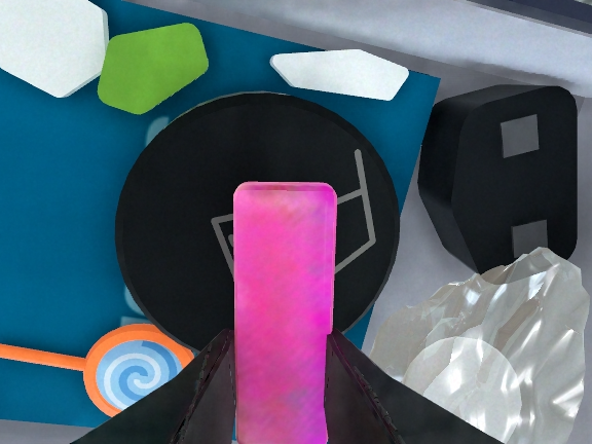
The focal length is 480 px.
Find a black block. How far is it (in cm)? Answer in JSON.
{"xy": [501, 161], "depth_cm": 16.0}
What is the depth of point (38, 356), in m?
0.175
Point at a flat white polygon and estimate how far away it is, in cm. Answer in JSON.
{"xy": [350, 72], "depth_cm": 15.5}
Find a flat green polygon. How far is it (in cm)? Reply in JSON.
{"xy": [140, 59], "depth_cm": 14.4}
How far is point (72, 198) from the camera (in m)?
0.165
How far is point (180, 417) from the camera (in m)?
0.063
